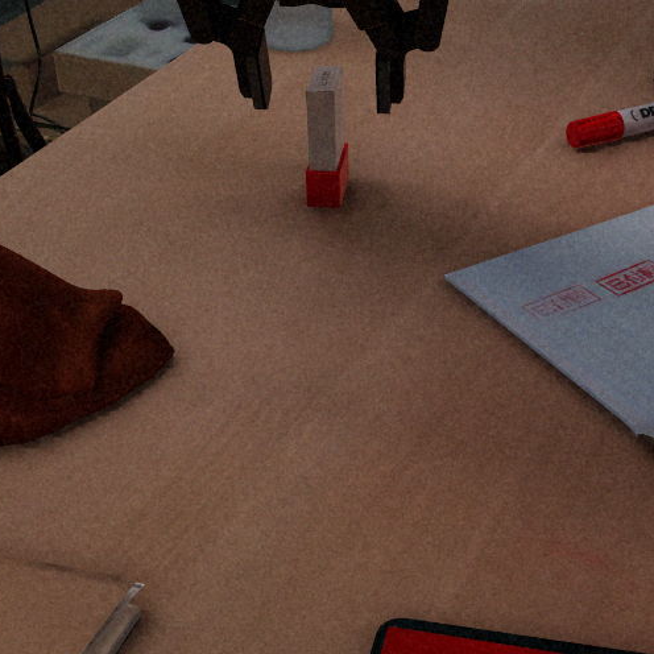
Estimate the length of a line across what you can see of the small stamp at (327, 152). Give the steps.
Physical size ≈ 7.4 cm
Endpoints: (327, 65), (327, 208)
Size in the image = 208 - 65 = 143 px
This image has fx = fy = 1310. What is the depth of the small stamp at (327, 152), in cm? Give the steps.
Distance from the camera = focal length × physical size / size in the image = 1310 × 7.4 / 143 = 67.8 cm
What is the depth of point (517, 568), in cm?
48.9
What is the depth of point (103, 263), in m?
0.665
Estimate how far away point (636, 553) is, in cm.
49.6
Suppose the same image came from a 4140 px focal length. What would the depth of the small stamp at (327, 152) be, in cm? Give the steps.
Distance from the camera = focal length × physical size / size in the image = 4140 × 7.4 / 143 = 214.2 cm
